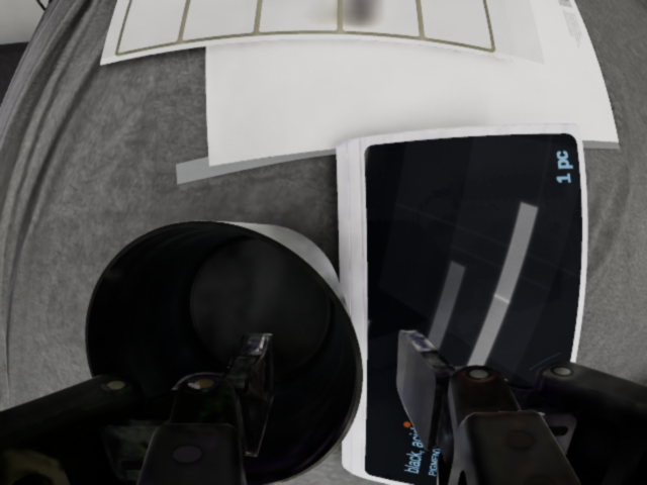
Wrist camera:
(1) How much left-right adjustment before the fingers are lined up with the spot at pixel [398, 169]?
a. 3.0 cm to the right
b. 3.0 cm to the left
Solution: a
(2) Robot, how far are your fingertips from the spot at pixel [591, 19]?
a. 16.6 cm
b. 32.8 cm
Solution: b
(3) teleop check: sideways distance from claw to the spot at pixel [275, 87]?
a. 3.2 cm to the right
b. 3.2 cm to the left
Solution: b
(4) How much reach is still needed along the approach axis to get level with the spot at pixel [275, 87]?
a. 7.1 cm
b. 4.3 cm
Solution: a
(5) Along the approach axis only, how far from the fingertips to the spot at pixel [398, 169]?
a. 4.3 cm
b. 8.7 cm
Solution: a
